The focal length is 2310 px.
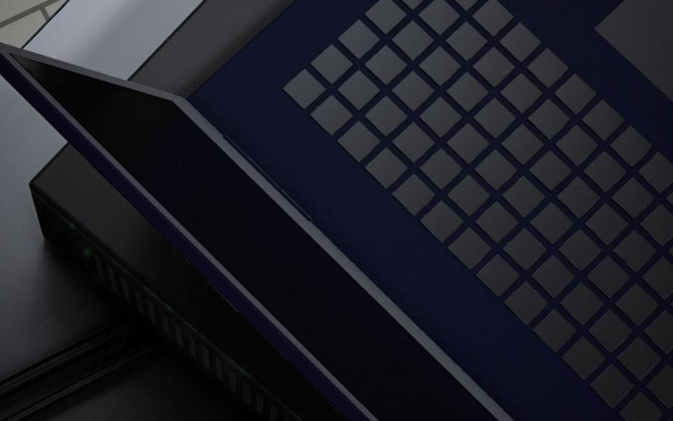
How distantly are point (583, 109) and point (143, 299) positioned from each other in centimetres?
23.9

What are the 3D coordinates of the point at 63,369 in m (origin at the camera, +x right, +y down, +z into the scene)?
(-0.142, 0.083, 1.205)

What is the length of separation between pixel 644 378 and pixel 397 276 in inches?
5.02

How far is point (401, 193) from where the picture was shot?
3.685 feet

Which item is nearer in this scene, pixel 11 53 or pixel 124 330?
pixel 11 53

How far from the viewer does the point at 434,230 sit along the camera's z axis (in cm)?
111.8

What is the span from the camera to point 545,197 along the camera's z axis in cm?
112.6

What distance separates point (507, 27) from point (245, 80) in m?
0.134

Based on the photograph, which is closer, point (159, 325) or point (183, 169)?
point (183, 169)

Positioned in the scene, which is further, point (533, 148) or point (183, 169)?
point (533, 148)

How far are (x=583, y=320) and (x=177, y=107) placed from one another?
0.220 metres

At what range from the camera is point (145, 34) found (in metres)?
1.263

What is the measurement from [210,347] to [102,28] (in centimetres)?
22.2

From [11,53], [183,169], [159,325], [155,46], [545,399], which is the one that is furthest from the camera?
[155,46]

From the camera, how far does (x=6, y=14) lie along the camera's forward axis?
6.725 feet

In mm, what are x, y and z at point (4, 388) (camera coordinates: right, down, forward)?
(-171, 92, 1189)

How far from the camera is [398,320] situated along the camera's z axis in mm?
1071

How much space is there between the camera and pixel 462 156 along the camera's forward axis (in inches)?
44.49

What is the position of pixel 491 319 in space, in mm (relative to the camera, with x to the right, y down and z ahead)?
(74, 52, 1107)

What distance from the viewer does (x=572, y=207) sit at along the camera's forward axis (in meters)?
1.125

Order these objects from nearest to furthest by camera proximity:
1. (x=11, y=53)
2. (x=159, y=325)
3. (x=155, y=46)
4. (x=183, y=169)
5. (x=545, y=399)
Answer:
(x=11, y=53) < (x=183, y=169) < (x=545, y=399) < (x=159, y=325) < (x=155, y=46)

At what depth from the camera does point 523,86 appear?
1142 mm

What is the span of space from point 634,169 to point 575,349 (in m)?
0.097
